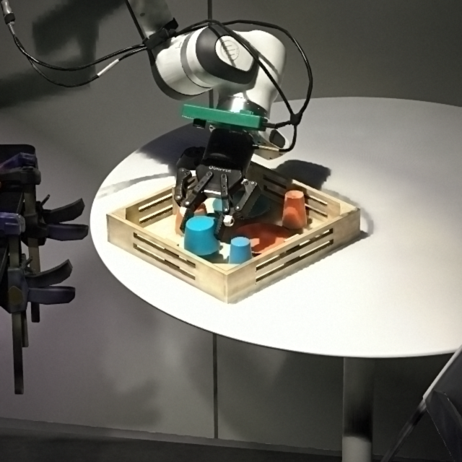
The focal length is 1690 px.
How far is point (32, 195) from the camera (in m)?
2.932
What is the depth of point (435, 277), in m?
2.638
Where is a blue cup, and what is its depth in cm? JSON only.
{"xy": [201, 229], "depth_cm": 264.2}
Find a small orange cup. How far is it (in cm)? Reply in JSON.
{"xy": [291, 213], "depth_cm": 276.7}
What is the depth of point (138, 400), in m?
4.050
